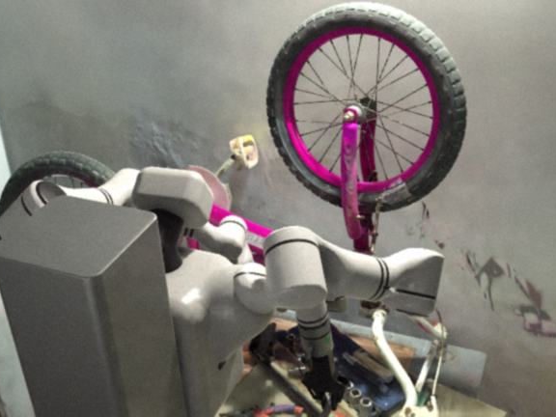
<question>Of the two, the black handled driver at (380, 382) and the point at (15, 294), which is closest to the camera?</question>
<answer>The point at (15, 294)</answer>
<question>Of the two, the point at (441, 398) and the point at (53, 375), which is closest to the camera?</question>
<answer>The point at (53, 375)</answer>
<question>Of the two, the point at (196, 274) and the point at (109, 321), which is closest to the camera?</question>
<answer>The point at (109, 321)</answer>
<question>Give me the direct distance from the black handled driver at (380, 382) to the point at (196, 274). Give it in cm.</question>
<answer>64.7 cm</answer>
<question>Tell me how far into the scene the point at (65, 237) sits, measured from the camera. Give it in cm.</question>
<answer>102.3 cm</answer>
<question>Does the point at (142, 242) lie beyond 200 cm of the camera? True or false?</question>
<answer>False</answer>
